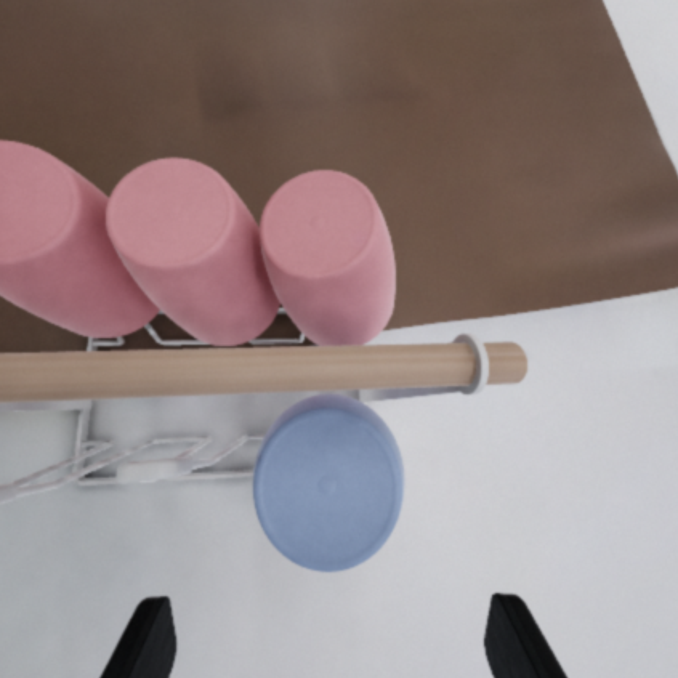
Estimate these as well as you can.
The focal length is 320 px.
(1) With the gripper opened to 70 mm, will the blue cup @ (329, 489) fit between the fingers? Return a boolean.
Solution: true
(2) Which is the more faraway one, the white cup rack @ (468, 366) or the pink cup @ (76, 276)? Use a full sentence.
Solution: In terms of distance to the camera, between the white cup rack @ (468, 366) and the pink cup @ (76, 276) the larger belongs to the pink cup.
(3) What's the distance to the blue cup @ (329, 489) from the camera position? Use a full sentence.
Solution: The depth of the blue cup @ (329, 489) is 111 mm.
